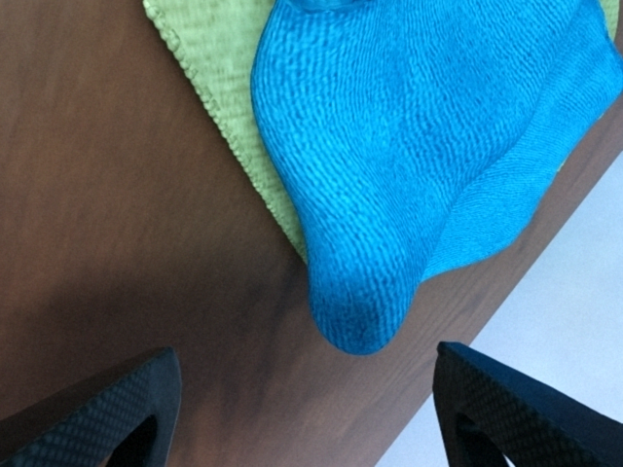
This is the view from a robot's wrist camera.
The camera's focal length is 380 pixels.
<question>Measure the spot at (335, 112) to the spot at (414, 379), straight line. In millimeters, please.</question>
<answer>362 millimeters</answer>
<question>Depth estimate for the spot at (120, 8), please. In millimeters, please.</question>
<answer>94 millimeters</answer>
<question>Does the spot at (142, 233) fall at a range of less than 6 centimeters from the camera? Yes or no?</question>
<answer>No</answer>
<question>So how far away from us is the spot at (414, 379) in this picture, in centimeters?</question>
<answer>40.0 centimeters</answer>
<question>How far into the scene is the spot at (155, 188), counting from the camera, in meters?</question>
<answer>0.125 meters</answer>
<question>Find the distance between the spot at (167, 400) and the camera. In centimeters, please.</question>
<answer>7.8 centimeters</answer>
